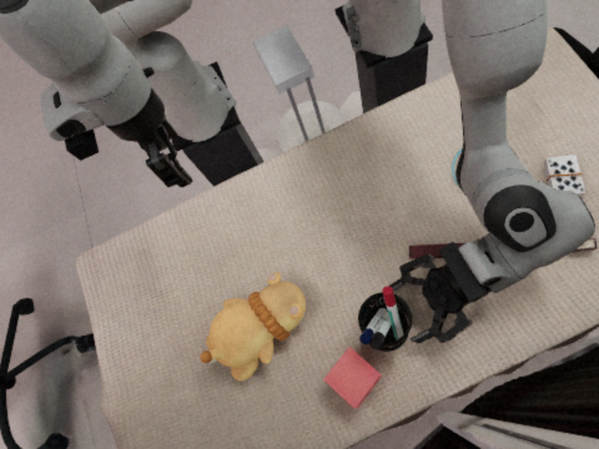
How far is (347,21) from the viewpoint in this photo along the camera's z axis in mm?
1092

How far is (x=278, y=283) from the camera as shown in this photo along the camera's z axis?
0.826 m

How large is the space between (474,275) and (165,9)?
67.1 centimetres

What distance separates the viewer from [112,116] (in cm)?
51.1

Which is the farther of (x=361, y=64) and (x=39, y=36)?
(x=361, y=64)

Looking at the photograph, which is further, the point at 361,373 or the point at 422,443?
the point at 422,443

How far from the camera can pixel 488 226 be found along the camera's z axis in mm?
619

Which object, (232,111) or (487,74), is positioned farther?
(232,111)

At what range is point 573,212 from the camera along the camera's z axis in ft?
1.998

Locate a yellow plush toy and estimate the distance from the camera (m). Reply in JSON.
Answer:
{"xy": [236, 349], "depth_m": 0.775}

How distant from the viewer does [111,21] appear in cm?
75.2

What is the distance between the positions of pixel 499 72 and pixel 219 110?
0.696 m

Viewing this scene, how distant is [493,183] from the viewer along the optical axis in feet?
2.012

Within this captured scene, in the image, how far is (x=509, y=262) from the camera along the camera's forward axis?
0.653 m

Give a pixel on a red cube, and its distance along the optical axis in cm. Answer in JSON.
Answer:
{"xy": [361, 373], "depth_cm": 73.6}

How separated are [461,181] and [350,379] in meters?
0.378

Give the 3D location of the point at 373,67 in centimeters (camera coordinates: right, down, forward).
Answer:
(17.8, -37.3, 104.5)

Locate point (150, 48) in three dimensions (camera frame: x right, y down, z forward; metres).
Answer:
(-0.287, -0.340, 0.856)

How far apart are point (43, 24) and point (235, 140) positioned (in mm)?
708
